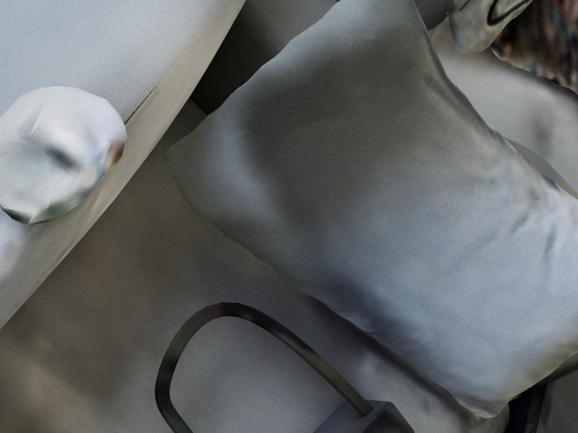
### I'd like to know which is nearer the camera: point <553, 88> or the dark grey case near <355, 428>.
[A] the dark grey case near <355, 428> [B] point <553, 88>
A

### How far from the camera would you say point <413, 404> is?
[A] 84 centimeters [B] 322 centimeters [C] 132 centimeters [D] 206 centimeters
D

### Camera-to-point <439, 348> range?
[A] 25 centimeters [B] 198 centimeters [C] 49 centimeters [D] 99 centimeters
B

